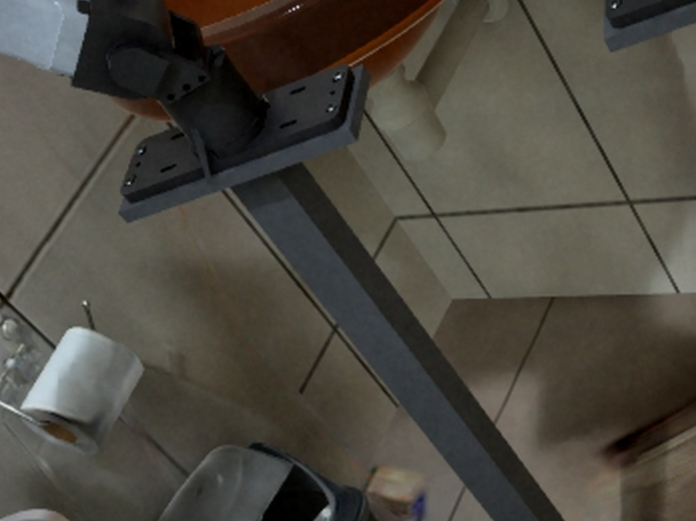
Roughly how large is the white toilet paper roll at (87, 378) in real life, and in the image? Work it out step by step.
Actual size ≈ 13.4 cm
Edge pixels: (51, 442), (111, 338)
Size in the image = √((111 − 51)² + (442 − 338)²) = 120 px
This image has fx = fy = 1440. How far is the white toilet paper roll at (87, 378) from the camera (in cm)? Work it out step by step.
Distance = focal length × actual size ÷ size in the image = 1440 × 13.4 ÷ 120 = 160.8 cm
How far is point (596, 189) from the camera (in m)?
1.864
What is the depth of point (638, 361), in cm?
192.7
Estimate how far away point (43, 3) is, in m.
0.980
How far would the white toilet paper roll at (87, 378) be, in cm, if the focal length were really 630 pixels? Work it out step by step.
Distance = focal length × actual size ÷ size in the image = 630 × 13.4 ÷ 120 = 70.3 cm
